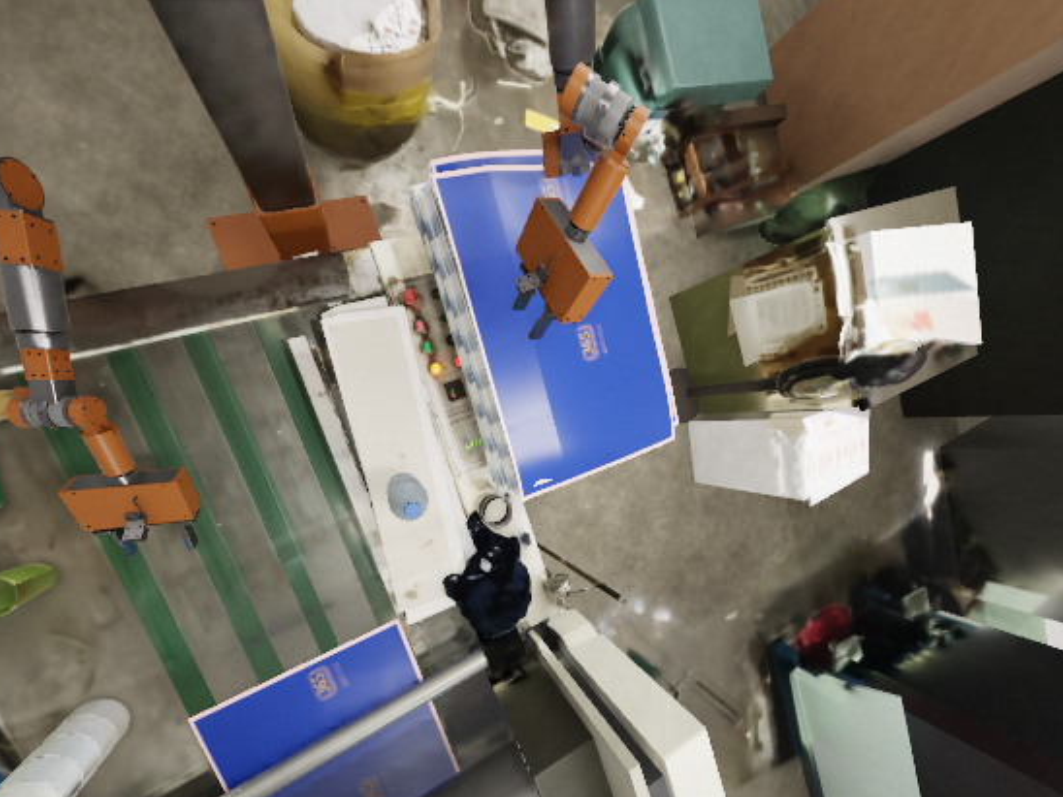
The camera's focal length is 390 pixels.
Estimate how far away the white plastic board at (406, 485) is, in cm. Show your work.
Real size ~ 73.9 cm
Opposite edges: (357, 312), (438, 598)
Size in the image = sqrt((438 - 357)**2 + (598 - 312)**2) = 297 px
Distance = focal length * real size / size in the image = 390 * 73.9 / 297 = 97.0 cm
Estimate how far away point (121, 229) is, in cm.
148.2
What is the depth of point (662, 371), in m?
1.016
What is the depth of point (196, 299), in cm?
83.7
